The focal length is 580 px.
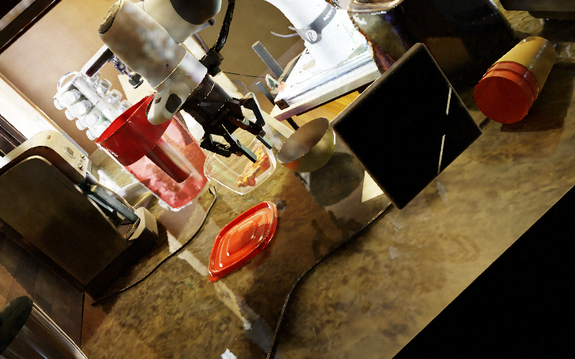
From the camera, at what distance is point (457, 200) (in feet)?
2.48

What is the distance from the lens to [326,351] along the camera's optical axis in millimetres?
713

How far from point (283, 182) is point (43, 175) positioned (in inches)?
20.63

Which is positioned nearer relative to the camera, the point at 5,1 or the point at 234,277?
the point at 5,1

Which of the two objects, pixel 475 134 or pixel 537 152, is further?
pixel 537 152

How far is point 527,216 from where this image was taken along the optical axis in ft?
2.15

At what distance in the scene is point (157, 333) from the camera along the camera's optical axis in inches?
40.67

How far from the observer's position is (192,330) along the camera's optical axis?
960 mm

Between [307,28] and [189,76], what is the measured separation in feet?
2.39

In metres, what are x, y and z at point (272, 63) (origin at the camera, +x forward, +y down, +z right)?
(1.950, -0.394, -0.049)

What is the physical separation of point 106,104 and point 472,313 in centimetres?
189.3

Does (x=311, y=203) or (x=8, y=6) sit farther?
(x=311, y=203)

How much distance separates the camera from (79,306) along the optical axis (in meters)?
1.37

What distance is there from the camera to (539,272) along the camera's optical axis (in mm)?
703

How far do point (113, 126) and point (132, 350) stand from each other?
23.73 inches

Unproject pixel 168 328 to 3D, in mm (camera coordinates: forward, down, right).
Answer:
(1020, 264, -210)

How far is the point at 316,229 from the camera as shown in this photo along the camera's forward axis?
935 millimetres
